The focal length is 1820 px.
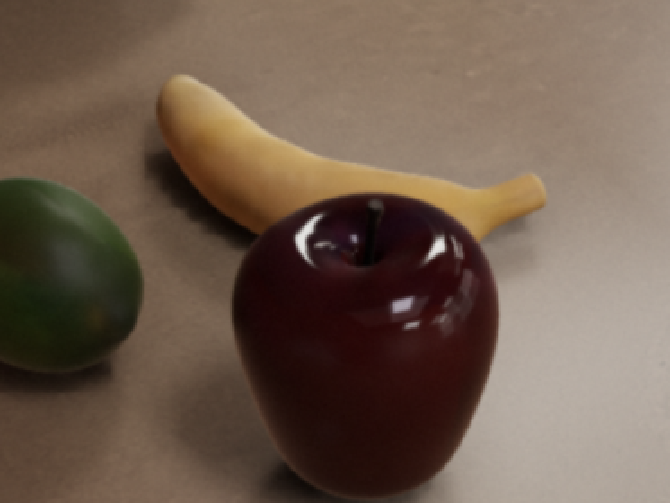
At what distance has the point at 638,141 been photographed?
70.0 centimetres

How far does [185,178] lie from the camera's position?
69.0 cm

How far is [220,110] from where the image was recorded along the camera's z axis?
0.663 meters

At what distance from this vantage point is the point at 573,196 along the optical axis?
2.191 feet

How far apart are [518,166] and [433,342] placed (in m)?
0.218

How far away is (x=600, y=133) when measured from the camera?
706 millimetres

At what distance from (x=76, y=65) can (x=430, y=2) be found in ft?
0.526

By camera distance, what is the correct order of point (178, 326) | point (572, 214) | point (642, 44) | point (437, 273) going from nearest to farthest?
point (437, 273)
point (178, 326)
point (572, 214)
point (642, 44)

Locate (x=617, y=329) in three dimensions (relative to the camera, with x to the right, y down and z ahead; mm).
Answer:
(93, 26, 597)

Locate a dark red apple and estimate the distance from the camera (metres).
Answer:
(320, 320), 0.481 metres

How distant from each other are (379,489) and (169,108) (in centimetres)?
21.6

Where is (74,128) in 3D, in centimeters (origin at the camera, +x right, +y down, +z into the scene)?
(-10.4, -4.9, 72.7)

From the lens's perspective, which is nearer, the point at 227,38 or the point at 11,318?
the point at 11,318

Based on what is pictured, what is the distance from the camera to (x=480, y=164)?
690 millimetres

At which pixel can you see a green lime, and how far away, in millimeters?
(35, 297), 551 millimeters

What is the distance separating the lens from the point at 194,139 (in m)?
0.655

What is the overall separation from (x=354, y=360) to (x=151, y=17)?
0.367 m

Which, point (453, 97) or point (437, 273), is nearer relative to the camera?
point (437, 273)

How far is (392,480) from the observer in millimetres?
511
